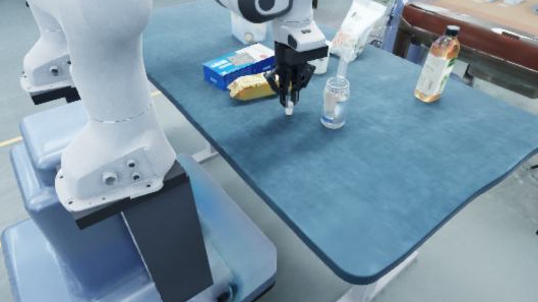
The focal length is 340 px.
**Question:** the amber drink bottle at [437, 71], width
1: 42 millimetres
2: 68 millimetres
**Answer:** 2

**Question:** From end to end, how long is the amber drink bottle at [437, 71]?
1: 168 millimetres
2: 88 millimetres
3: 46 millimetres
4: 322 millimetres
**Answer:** 1

